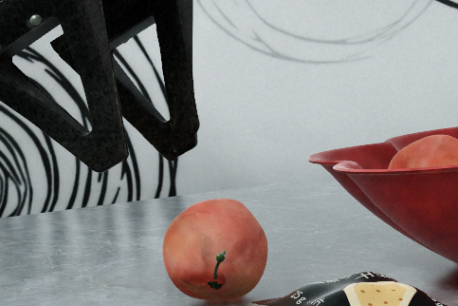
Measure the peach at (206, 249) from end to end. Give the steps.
True size: about 4.3 cm
Opposite edges: (162, 249), (268, 249)
Apparent size = 268 - 162 = 106 px
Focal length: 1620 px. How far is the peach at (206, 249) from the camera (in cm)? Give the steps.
Depth = focal length * true size / apparent size = 1620 * 4.3 / 106 = 65.7 cm
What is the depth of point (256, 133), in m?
1.213
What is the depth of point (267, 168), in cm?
121.5
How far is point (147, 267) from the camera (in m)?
0.783
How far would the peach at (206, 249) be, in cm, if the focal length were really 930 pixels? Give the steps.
Depth = focal length * true size / apparent size = 930 * 4.3 / 106 = 37.7 cm
